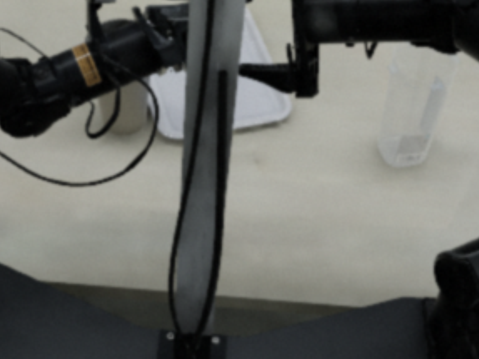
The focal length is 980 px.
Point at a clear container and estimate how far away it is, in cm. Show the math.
Pixel: (406, 102)
Opposite edges: (385, 97), (440, 116)
Size in pixels = sqrt((440 - 385)^2 + (116 - 97)^2) = 58 px
True size ≈ 7.3 cm
Distance from the camera = focal length * true size / size in pixels = 980 * 7.3 / 58 = 123.3 cm
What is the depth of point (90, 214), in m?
1.264
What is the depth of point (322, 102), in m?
1.390
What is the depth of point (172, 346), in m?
1.090
